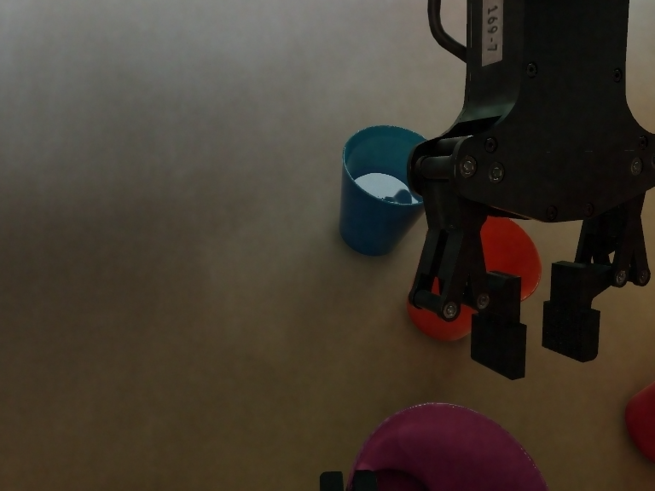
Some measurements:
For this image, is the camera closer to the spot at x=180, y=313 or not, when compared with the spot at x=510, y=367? no
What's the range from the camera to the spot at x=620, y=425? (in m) 0.332 meters
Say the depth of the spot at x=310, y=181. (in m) 0.416 meters
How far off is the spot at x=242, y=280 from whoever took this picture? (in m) 0.352 meters
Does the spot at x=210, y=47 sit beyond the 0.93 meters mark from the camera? no
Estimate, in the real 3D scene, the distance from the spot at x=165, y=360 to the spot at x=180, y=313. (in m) 0.034 meters
